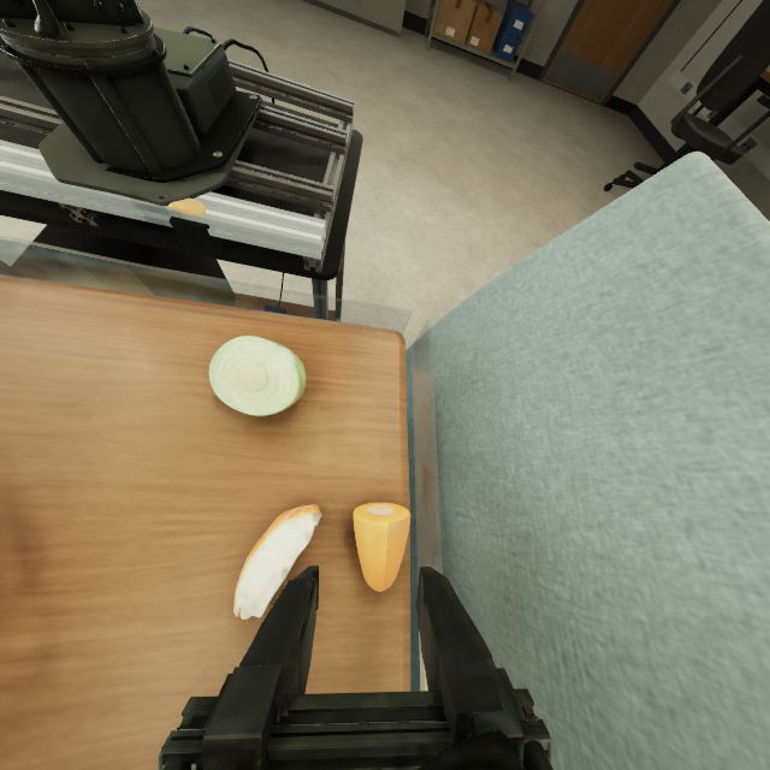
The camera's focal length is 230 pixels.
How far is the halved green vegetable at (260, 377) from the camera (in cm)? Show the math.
Real size ~ 6.2 cm
Endpoints: (210, 361), (303, 392)
Apparent size = sqrt((303 - 210)**2 + (392 - 361)**2) = 98 px
Distance from the camera = focal length * real size / apparent size = 230 * 6.2 / 98 = 14.6 cm
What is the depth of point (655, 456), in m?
0.127
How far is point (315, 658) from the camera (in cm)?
13.2
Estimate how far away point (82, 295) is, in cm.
18.0
